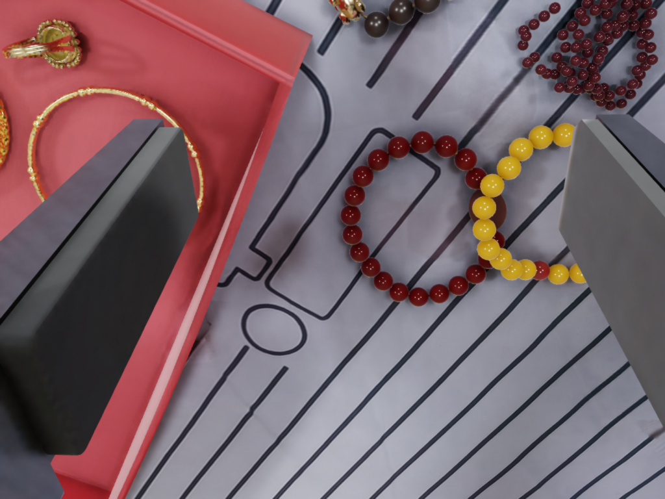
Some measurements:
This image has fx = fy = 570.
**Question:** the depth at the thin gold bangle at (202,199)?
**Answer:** That's 199 millimeters.

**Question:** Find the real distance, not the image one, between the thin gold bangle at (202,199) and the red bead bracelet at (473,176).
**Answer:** They're about 94 millimeters apart.

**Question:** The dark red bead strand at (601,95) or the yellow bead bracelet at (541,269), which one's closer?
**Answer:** The dark red bead strand is nearer.

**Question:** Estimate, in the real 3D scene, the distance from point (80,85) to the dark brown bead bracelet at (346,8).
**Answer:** Straight line: 91 millimeters.

